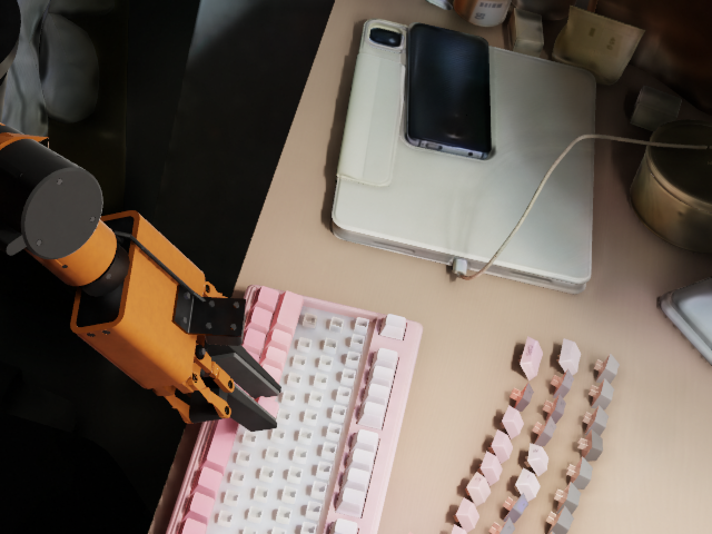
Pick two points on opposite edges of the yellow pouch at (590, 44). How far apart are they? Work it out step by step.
Physical size ≈ 6.8 cm
Edges: (560, 31), (629, 60)
Apparent size = √((629 - 560)² + (60 - 31)²) = 75 px
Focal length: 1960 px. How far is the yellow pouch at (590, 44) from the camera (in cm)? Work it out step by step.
Distance = focal length × physical size / apparent size = 1960 × 6.8 / 75 = 177.7 cm
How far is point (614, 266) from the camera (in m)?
1.65
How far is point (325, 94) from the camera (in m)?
1.72
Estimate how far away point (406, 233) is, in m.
1.59
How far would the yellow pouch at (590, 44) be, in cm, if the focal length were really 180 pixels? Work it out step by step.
Distance = focal length × physical size / apparent size = 180 × 6.8 / 75 = 16.3 cm
